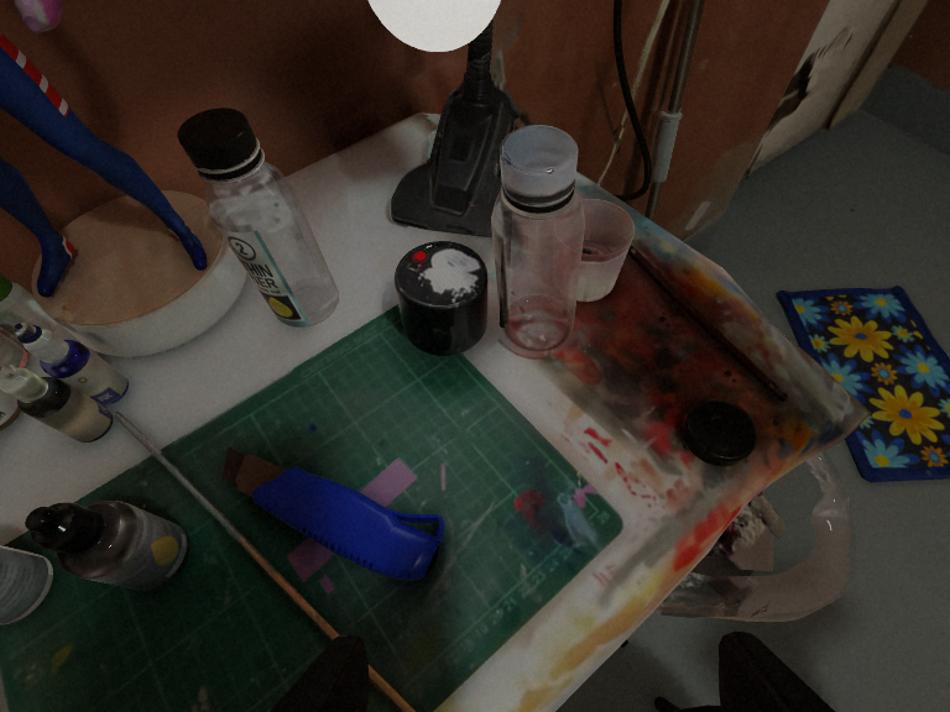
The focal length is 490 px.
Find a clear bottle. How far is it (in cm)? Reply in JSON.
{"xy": [548, 255], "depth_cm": 26.7}
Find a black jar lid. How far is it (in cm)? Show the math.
Position in the image: (710, 438)
Edges: (695, 456), (742, 409)
Span in the image = sqrt((742 - 695)**2 + (456 - 409)**2) = 66 px
True span ~ 4.2 cm
Distance = focal length * true span / span in the image = 490 * 4.2 / 66 = 31.2 cm
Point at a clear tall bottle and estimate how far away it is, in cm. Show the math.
Position in the image: (252, 228)
Edges: (233, 252), (305, 217)
Span in the image = sqrt((305 - 233)**2 + (252 - 217)**2) = 80 px
True span ~ 4.8 cm
Distance = focal length * true span / span in the image = 490 * 4.8 / 80 = 29.4 cm
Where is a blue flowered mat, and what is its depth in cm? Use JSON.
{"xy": [887, 347], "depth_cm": 117.0}
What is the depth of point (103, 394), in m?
0.325
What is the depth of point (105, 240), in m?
0.363
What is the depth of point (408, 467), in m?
0.305
